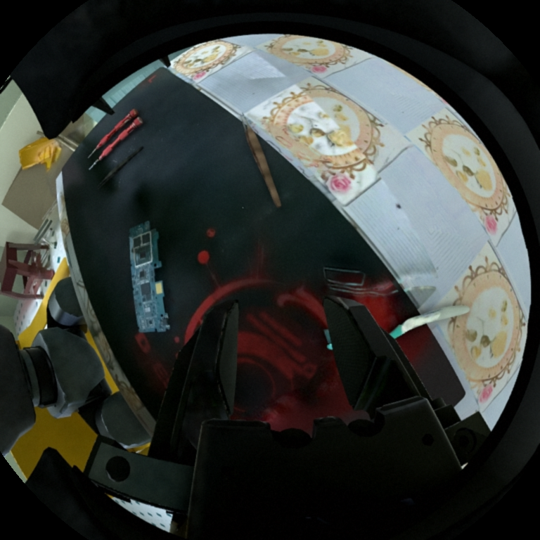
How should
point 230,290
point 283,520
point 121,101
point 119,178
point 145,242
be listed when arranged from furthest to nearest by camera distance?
point 121,101 → point 119,178 → point 145,242 → point 230,290 → point 283,520

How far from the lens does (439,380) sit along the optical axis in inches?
6.00

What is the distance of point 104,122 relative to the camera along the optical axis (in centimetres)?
28.6

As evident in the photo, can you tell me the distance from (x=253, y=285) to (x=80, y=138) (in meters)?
1.606

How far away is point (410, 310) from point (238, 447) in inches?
7.63

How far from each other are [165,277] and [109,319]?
0.351ft

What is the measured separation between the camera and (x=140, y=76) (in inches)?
29.66

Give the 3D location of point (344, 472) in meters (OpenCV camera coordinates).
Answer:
(0.009, 0.023, 0.017)

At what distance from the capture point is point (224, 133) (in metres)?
0.221

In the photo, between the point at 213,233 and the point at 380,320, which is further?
the point at 213,233

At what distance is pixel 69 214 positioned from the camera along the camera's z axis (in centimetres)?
26.7

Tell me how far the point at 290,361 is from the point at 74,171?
0.487m

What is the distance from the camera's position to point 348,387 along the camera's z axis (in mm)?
68

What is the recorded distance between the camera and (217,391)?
2.18 inches

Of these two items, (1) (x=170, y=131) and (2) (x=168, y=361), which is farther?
(1) (x=170, y=131)

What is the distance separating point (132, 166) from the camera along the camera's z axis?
24.4 cm

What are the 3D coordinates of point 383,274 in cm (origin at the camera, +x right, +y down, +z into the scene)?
(9.7, 0.4, 17.5)
